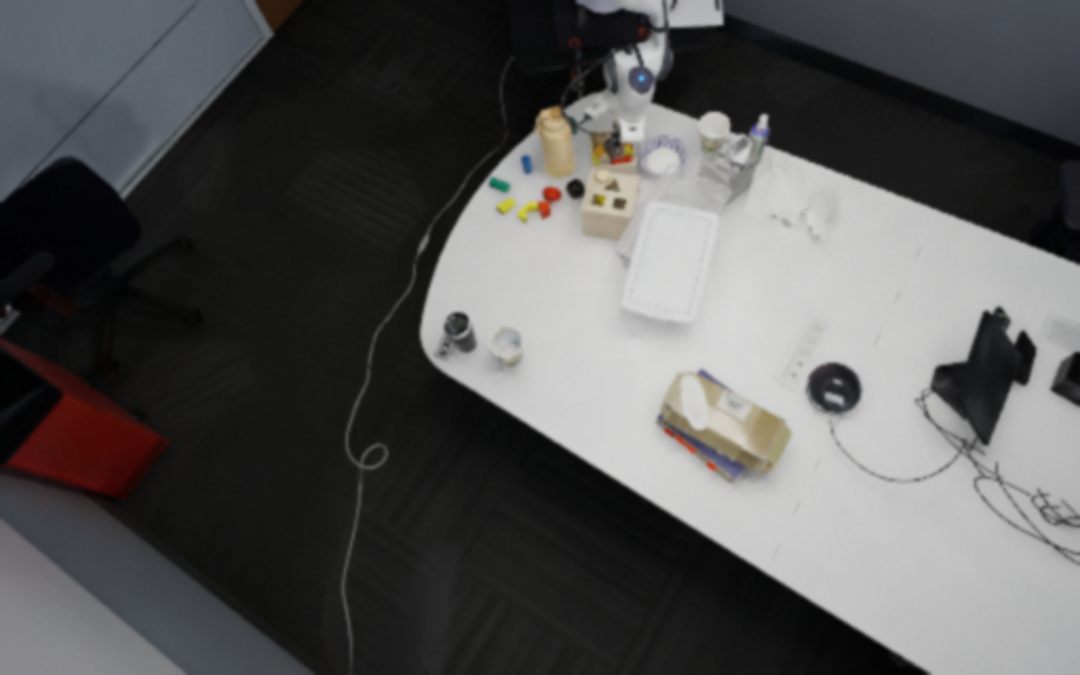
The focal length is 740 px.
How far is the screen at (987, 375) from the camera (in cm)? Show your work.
Real size ≈ 22.0 cm
Edge pixels: (955, 413), (1014, 344)
Size in the image = √((1014 - 955)² + (413 - 344)²) = 91 px
Distance = focal length × real size / size in the image = 740 × 22.0 / 91 = 178.9 cm
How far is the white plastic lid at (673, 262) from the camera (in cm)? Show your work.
Real size ≈ 20.4 cm
Edge pixels: (633, 252), (708, 271)
Size in the image = √((708 - 633)² + (271 - 252)²) = 77 px
Distance = focal length × real size / size in the image = 740 × 20.4 / 77 = 196.1 cm
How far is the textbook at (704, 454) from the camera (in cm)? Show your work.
Real size ≈ 23.3 cm
Edge pixels: (658, 425), (737, 474)
Size in the image = √((737 - 658)² + (474 - 425)²) = 93 px
Distance = focal length × real size / size in the image = 740 × 23.3 / 93 = 185.4 cm
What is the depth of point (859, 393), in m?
1.872
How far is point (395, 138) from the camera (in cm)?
323.2
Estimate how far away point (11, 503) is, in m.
2.051
